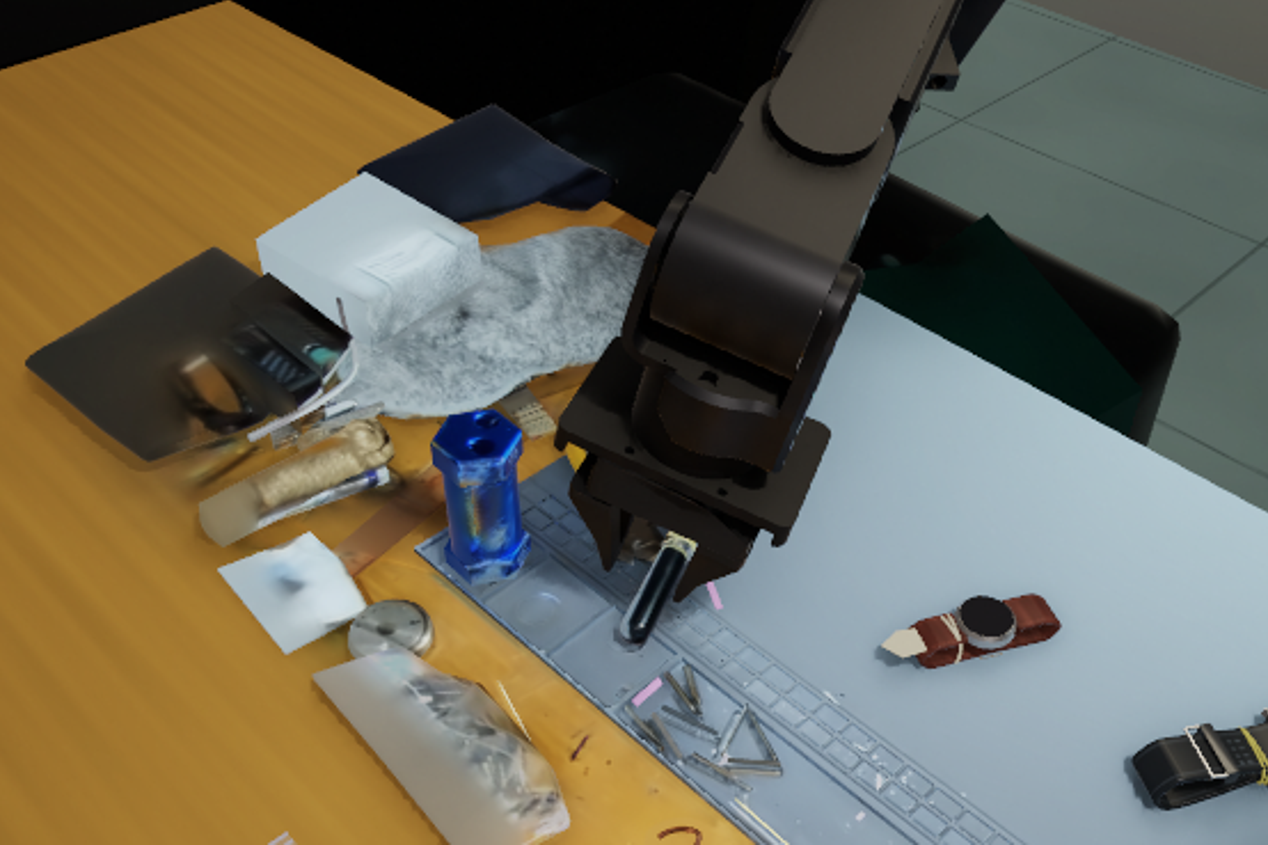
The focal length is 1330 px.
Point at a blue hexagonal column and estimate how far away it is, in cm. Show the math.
Position in the image: (495, 546)
Opposite edges: (446, 501), (519, 492)
Size in the image = √((519 - 446)² + (501 - 492)²) = 74 px
Physical size ≈ 3.3 cm
Distance = focal length × physical size / size in the image = 1330 × 3.3 / 74 = 59.3 cm
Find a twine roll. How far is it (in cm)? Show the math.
Position in the image: (344, 447)
Opposite edges: (199, 520), (384, 428)
Size in the image = √((384 - 199)² + (520 - 428)²) = 207 px
Physical size ≈ 9.8 cm
Distance = focal length × physical size / size in the image = 1330 × 9.8 / 207 = 63.0 cm
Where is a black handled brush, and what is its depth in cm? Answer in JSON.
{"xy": [658, 587], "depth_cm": 61.7}
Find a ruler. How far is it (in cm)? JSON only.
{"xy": [371, 539], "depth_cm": 65.4}
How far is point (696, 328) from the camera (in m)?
0.479
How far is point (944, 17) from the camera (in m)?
0.543
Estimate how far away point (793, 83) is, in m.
0.497
